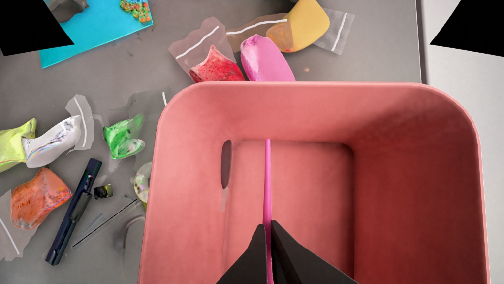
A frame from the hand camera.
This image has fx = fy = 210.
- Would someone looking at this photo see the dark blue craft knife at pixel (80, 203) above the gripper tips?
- Yes.
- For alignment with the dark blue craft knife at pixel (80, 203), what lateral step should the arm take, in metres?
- Left: 0.184m.
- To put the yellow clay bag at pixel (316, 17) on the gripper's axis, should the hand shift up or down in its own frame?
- Up.
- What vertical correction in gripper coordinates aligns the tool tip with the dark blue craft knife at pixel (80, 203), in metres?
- Down: 0.039m.
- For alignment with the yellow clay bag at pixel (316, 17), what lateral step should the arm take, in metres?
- Right: 0.056m.
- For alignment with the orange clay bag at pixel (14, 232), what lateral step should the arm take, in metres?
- Left: 0.259m.
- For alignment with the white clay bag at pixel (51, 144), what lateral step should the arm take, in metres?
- Left: 0.207m.
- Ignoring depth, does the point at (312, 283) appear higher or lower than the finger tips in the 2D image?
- Lower.
